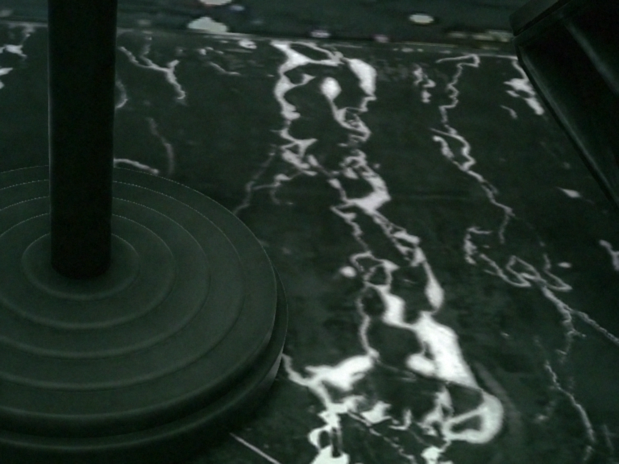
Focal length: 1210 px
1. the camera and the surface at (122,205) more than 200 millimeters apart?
yes
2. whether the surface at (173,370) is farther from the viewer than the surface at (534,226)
no
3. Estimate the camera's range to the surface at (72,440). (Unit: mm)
~287 millimeters
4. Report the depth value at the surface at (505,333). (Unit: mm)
~359 millimeters
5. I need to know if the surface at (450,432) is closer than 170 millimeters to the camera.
no
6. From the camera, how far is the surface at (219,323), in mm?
~315 millimeters
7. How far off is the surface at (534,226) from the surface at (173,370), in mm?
~155 millimeters
